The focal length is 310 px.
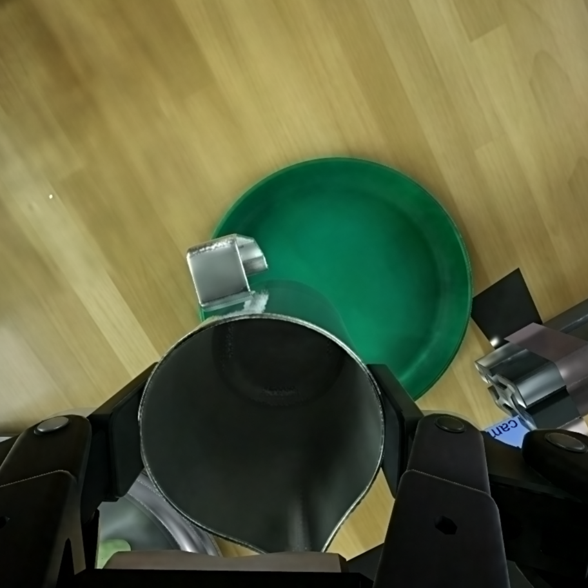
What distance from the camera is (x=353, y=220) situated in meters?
0.22

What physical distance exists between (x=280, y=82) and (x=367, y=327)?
18.2 centimetres

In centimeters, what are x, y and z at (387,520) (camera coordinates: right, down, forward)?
(7.9, 19.1, 25.7)

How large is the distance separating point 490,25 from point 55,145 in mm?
308

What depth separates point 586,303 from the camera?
0.23m

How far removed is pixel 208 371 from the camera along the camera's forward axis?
0.14m

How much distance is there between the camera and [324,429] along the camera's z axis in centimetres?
12.8

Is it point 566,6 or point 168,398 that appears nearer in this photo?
point 168,398

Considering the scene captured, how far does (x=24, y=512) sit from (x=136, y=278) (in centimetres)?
21.1

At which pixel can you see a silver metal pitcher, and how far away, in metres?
(232, 392), 0.158 metres

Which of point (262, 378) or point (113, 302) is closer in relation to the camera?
point (262, 378)

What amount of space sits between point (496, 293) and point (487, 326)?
26 mm

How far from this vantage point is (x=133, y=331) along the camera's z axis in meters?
0.23

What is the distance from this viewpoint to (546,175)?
222mm

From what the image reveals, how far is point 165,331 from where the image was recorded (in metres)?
0.23

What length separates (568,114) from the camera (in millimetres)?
217

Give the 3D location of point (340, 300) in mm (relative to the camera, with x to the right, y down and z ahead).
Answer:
(35, 5, 227)
